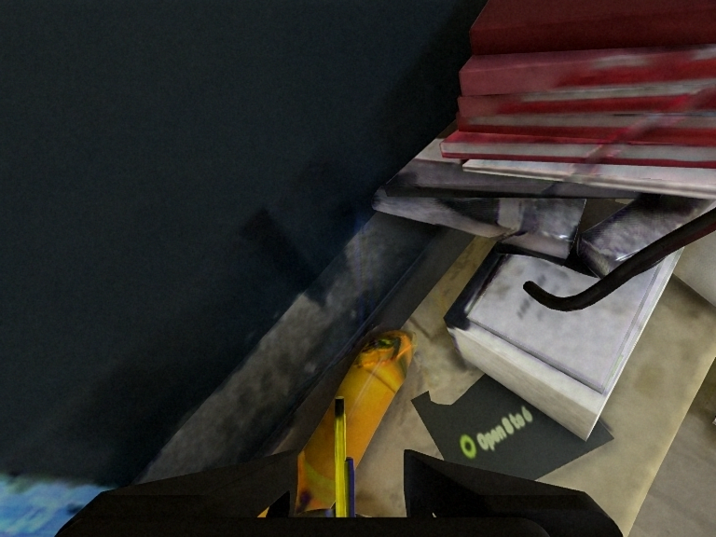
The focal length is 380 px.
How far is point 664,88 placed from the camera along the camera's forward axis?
0.12 m

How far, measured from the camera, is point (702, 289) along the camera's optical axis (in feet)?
0.61

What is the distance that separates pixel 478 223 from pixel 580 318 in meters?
0.06

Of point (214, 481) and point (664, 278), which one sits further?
point (664, 278)

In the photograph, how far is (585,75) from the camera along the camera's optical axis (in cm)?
12.6

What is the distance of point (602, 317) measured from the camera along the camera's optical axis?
15.3 cm

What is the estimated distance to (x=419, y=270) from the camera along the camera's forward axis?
226mm

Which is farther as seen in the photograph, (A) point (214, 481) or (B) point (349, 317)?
(B) point (349, 317)

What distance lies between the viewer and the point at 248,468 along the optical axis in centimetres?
8.5

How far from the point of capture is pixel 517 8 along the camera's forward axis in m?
0.14

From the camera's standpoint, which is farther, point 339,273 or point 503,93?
point 339,273

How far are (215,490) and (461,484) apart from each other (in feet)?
0.14

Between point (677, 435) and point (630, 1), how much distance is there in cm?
53.6

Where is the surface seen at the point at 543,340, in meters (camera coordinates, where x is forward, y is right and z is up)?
(0.156, 0.076, -0.030)

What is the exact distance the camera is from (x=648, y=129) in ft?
0.43

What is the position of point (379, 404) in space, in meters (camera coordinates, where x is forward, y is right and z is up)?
(0.194, 0.011, -0.070)

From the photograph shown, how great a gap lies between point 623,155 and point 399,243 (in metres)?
0.12
